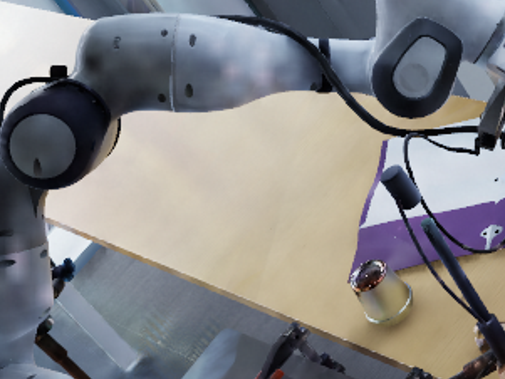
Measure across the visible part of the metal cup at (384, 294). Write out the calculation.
True span ≈ 9.3 cm
Edge pixels: (368, 261), (398, 321)
Span in the image = √((398 - 368)² + (321 - 261)²) = 67 px
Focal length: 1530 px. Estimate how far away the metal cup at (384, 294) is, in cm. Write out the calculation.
Distance from the camera = focal length · true span / span in the image = 1530 · 9.3 / 67 = 212.4 cm
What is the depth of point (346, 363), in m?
3.249
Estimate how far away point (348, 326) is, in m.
2.179
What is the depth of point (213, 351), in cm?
227.2
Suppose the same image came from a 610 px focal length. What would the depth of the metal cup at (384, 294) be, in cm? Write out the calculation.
Distance from the camera = focal length · true span / span in the image = 610 · 9.3 / 67 = 84.7 cm
